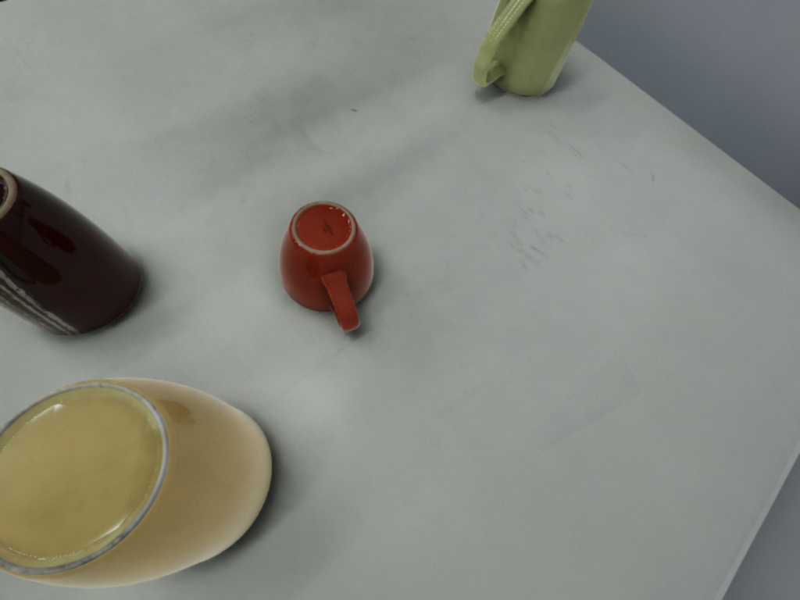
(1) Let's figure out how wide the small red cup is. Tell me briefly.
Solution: About 6.2 centimetres, judging by the image.
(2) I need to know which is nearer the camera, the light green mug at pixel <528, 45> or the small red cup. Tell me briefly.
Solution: The small red cup, I think.
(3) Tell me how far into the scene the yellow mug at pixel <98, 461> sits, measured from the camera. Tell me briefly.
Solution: About 12.2 centimetres from the camera.
